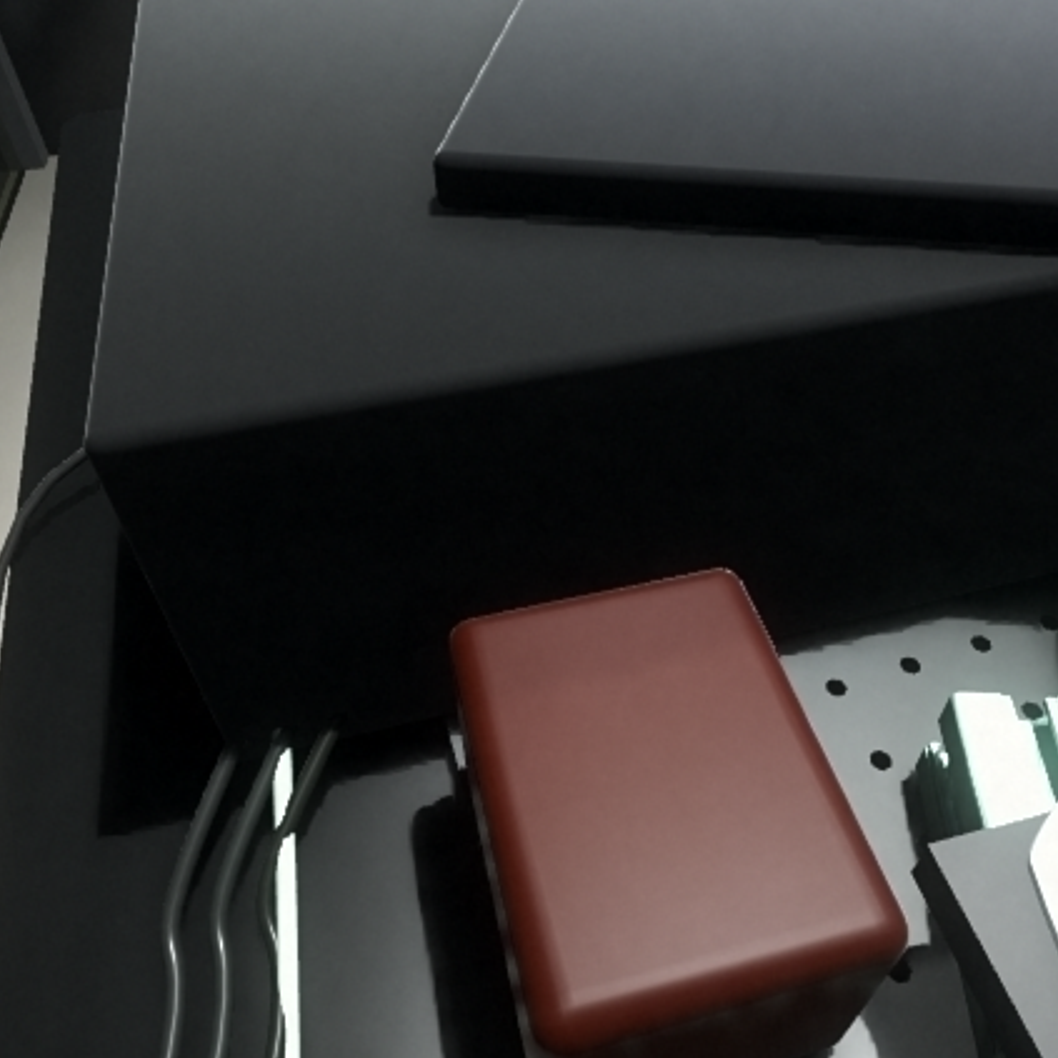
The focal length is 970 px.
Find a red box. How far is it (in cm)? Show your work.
Position in the image: (604, 849)
Opposite edges: (490, 878), (850, 804)
Size in the image = sqrt((850 - 490)**2 + (878 - 804)**2) = 368 px
Physical size ~ 7.2 cm
Distance = focal length * physical size / size in the image = 970 * 7.2 / 368 = 19.0 cm
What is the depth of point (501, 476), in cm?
22.2
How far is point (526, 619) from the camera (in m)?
0.22
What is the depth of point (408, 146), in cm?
27.8
